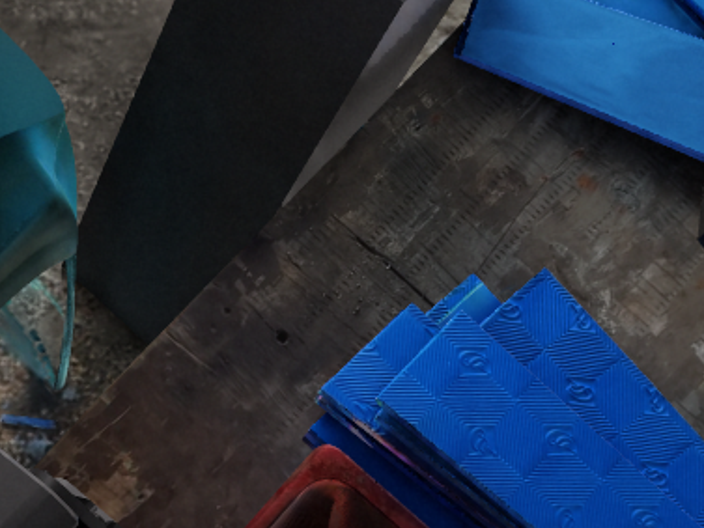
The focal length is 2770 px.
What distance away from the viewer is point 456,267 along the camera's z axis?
180.4 centimetres

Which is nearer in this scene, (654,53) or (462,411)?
(462,411)

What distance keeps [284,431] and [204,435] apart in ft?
0.168

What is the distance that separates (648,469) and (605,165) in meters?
0.257

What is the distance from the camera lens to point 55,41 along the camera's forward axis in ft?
8.210

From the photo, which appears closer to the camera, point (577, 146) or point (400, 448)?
point (400, 448)

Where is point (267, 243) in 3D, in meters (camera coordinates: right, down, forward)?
(-0.054, -0.013, 1.778)

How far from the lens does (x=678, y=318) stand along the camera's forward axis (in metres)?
1.830

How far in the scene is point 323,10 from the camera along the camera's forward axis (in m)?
1.788

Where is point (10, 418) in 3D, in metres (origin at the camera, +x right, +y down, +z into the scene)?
(-0.292, 0.132, 2.370)

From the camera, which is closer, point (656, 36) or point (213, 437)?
point (213, 437)

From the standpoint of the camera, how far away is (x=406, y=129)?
182.8 centimetres

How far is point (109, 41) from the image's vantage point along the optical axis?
2.516 metres

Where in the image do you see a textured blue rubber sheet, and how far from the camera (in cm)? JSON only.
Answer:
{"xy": [574, 465], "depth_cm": 162.1}

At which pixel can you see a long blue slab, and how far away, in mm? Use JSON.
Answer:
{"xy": [607, 60], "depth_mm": 1846}

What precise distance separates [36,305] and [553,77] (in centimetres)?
72.4

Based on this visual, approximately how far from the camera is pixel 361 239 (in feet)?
5.887

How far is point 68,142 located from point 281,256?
279mm

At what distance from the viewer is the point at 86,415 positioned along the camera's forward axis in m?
1.711
